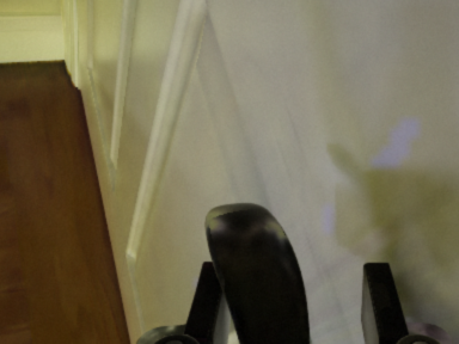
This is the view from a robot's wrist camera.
Question: In this image, is the spot at pixel (398, 65) less than 6 centimetres from the tips of the fingers? (Y/N)
Answer: N

Question: How far must I translate sideways so my jaws align with the spot at pixel (359, 217)? Roughly is fine.
Answer: 2 centimetres right

Question: In the wrist camera image, what side-to-side and up-down translation aligns the tool tip with the spot at pixel (281, 54)? Roughly is fine.
Answer: 1 centimetre left; 6 centimetres up

Question: Advance the TCP 5 centimetres along its approach direction: would it remain short of the spot at pixel (281, 54)? (Y/N)
Answer: Y

Question: Question for the scene: gripper goes 4 centimetres ahead in its facing direction — is the spot at pixel (359, 217) still beyond it? (Y/N)
Answer: N

Question: in my own camera frame should I move up or down so I'm pointing straight at the spot at pixel (359, 217)
Answer: up

